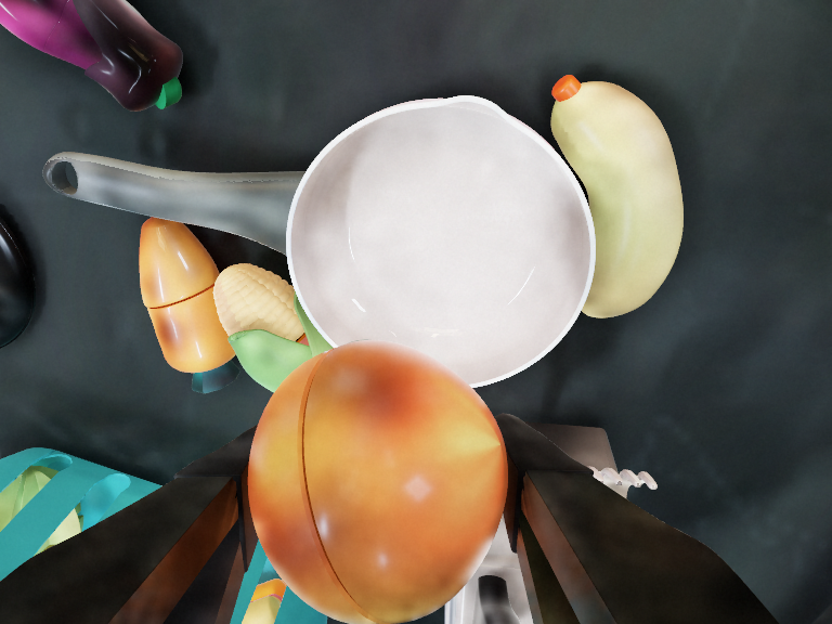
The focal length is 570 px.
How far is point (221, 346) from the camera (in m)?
0.25
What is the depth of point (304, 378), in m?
0.11
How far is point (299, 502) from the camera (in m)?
0.10
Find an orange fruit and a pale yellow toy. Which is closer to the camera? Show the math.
Orange fruit: at (390, 457), depth ~ 10.1 cm
Pale yellow toy: at (631, 166), depth ~ 19.1 cm
Compare the depths: 10.1 < 19.1
Closer: orange fruit
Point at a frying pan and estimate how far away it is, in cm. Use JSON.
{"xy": [479, 268], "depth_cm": 24.3}
